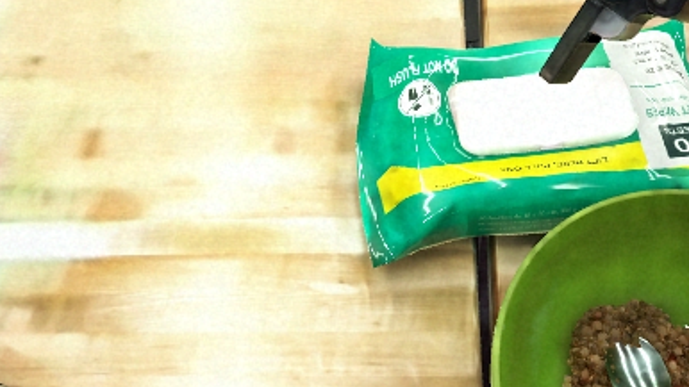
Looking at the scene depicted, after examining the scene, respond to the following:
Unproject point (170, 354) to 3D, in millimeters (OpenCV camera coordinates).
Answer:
(-104, 97, 409)

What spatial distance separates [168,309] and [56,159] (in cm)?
15.9

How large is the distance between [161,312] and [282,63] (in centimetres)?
21.2

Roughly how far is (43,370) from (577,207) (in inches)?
13.25

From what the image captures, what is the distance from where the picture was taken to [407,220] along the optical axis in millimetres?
395

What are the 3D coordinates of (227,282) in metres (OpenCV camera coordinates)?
(-0.074, 0.057, 0.428)

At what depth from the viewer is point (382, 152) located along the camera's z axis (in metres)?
0.43

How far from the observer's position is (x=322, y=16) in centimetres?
54.0

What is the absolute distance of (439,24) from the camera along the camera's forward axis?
51.9 centimetres

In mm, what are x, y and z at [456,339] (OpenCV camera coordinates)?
(67, 87, 389)

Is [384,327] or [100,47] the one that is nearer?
[384,327]

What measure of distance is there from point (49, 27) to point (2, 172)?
0.480 ft

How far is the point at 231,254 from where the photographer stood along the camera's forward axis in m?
0.44

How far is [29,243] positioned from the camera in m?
0.46

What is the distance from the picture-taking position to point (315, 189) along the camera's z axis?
1.492ft

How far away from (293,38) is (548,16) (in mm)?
206

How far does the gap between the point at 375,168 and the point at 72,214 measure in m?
0.22

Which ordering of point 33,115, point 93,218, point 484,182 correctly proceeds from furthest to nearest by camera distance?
point 33,115, point 93,218, point 484,182

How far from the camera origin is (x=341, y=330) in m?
0.40

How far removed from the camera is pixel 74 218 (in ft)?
1.54

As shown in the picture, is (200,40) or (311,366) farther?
(200,40)

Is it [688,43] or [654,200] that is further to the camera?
[688,43]

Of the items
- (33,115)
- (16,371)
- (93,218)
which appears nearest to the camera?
(16,371)
